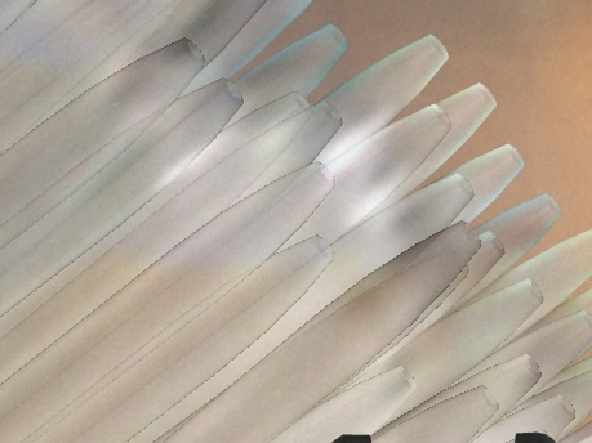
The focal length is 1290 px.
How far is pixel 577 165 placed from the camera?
17.3cm

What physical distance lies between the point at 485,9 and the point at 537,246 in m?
0.04

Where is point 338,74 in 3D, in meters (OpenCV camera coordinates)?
(0.006, -0.019, 0.169)

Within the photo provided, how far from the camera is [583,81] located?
0.546 ft

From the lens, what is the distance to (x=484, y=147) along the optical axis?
0.567ft

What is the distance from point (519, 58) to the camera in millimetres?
166

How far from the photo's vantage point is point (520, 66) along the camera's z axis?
16.6cm

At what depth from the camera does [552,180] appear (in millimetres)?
174

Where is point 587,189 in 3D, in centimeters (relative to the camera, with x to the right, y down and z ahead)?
(4.0, -0.4, 17.5)

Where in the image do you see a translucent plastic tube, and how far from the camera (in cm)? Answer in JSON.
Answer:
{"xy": [41, 241], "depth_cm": 15.5}

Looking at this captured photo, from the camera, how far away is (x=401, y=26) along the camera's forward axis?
6.49 inches

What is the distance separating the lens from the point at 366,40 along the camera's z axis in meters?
0.17
